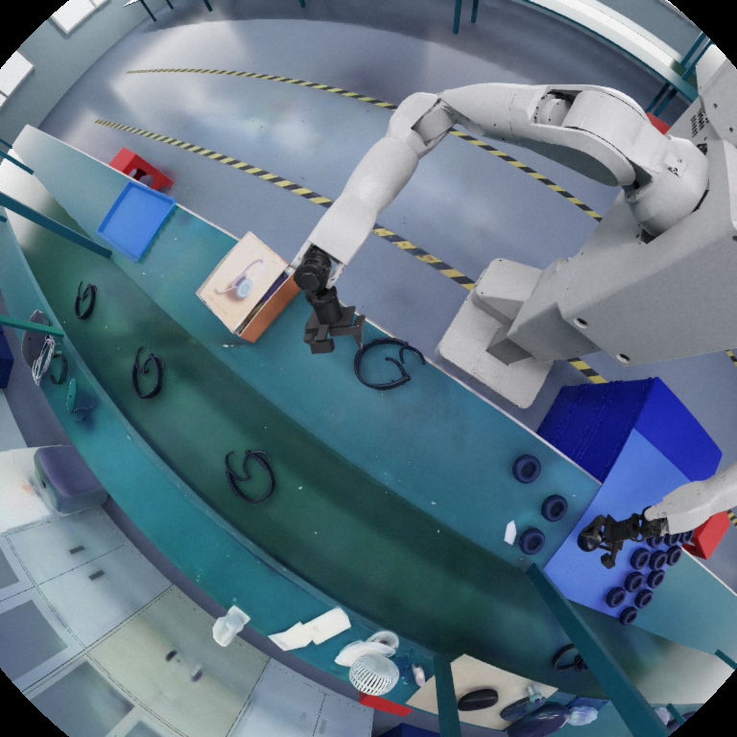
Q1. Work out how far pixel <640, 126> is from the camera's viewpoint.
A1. 213 millimeters

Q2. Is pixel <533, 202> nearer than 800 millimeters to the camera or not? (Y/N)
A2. N

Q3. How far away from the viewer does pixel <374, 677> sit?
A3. 622 millimeters

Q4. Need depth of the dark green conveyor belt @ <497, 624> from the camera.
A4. 784 millimeters

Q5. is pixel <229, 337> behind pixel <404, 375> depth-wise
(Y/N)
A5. Y

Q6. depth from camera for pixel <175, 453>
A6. 928 millimeters

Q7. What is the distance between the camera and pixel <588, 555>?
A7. 768 millimeters

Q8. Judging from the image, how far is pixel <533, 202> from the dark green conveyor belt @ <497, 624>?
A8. 2121 millimeters

